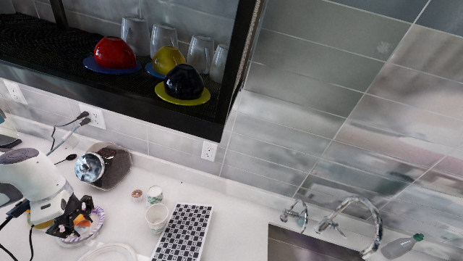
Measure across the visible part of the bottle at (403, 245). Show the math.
Real size ≈ 20.7 cm
Edges: (382, 254), (423, 238)
Size in pixels = √((423 − 382)² + (254 − 238)²) = 44 px
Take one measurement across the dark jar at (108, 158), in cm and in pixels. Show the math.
Real size ≈ 23.4 cm
Edges: (108, 141), (109, 189)
Size in pixels = √((109 − 108)² + (189 − 141)²) = 48 px
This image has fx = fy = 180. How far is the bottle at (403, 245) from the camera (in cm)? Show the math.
Distance from the camera = focal length × real size / size in pixels = 180 × 20.7 / 44 = 84.7 cm
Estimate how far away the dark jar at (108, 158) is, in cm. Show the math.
Distance from the camera = focal length × real size / size in pixels = 180 × 23.4 / 48 = 87.8 cm
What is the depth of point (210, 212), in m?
0.849
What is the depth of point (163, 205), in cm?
78.3
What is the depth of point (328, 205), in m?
0.952
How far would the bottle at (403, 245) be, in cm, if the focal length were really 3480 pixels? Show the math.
Distance from the camera = focal length × real size / size in pixels = 3480 × 20.7 / 44 = 1637.2 cm
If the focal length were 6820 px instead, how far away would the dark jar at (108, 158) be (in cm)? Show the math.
Distance from the camera = focal length × real size / size in pixels = 6820 × 23.4 / 48 = 3324.8 cm
